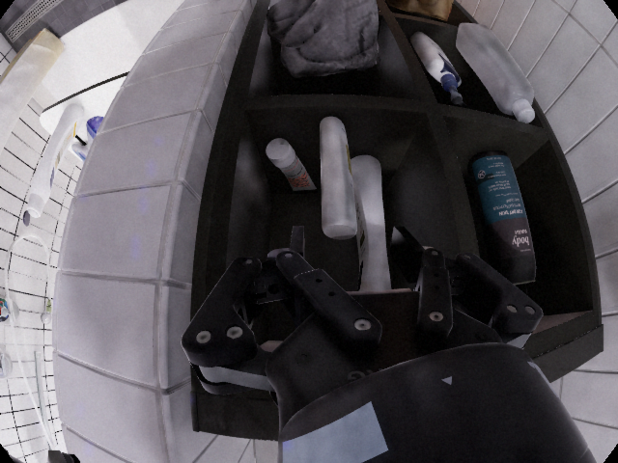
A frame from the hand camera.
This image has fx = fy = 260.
* **the body wash bottle at 492,178 depth (from camera):** 26.1 cm
* **the spot at pixel 180,168 depth value:** 17.8 cm
* **less depth (the small white tube at 299,180 vs the spot at pixel 172,454):** The spot at pixel 172,454
* **line length the white bottle at 61,139 to the white container at 340,198:** 49.0 cm
* **the white container at 340,198 or the white bottle at 61,139 in front:** The white container
* **the spot at pixel 394,245 distance from lens:** 16.3 cm
